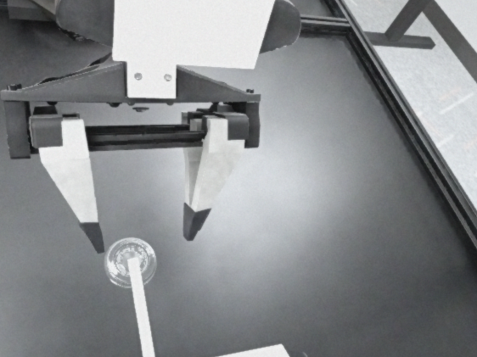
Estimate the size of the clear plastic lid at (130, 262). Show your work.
Real size ≈ 4.6 cm
Edge pixels: (103, 262), (156, 262)
Size in the image = 156 − 103 = 53 px
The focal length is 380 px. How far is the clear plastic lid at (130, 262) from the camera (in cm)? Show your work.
Distance from the camera = focal length × real size / size in the image = 380 × 4.6 / 53 = 33.0 cm
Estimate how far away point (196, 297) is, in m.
0.35
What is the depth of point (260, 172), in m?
0.45
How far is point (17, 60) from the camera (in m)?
0.43
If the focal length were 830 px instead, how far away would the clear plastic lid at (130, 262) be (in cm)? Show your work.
Distance from the camera = focal length × real size / size in the image = 830 × 4.6 / 53 = 72.0 cm
